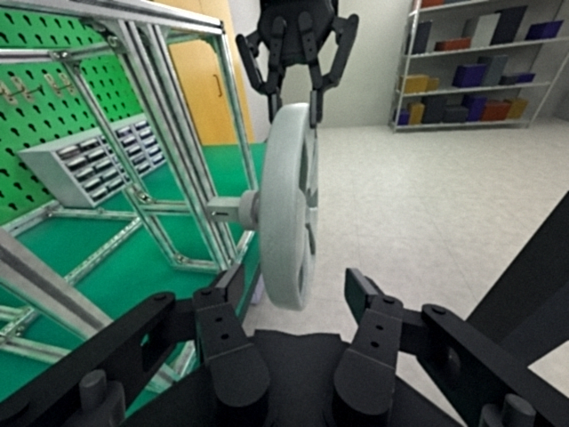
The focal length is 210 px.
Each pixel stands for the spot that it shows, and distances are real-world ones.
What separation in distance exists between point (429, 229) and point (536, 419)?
1.940 metres

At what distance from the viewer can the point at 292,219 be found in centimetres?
18.5

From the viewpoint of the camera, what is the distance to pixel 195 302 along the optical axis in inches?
3.54

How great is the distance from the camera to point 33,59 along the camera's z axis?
41.3cm

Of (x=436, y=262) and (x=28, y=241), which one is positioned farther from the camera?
(x=436, y=262)

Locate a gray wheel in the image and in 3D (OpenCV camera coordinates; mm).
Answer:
(292, 201), at (7, -11, 184)

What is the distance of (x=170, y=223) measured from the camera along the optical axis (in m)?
0.656

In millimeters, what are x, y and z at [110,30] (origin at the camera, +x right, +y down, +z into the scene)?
(-162, -171, 196)

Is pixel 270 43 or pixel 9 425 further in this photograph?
pixel 270 43

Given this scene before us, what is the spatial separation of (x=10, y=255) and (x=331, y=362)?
0.215 meters

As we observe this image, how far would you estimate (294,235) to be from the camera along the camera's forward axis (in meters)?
0.189

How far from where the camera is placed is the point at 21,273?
0.147 m

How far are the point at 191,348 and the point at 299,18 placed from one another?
0.458 meters

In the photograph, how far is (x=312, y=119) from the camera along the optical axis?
0.783ft

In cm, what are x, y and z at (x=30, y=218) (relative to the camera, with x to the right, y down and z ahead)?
(-87.7, 1.7, 72.5)

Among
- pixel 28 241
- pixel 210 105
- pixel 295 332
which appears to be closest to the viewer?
pixel 28 241

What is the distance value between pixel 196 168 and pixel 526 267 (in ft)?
3.022

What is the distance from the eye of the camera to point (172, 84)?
0.905 ft
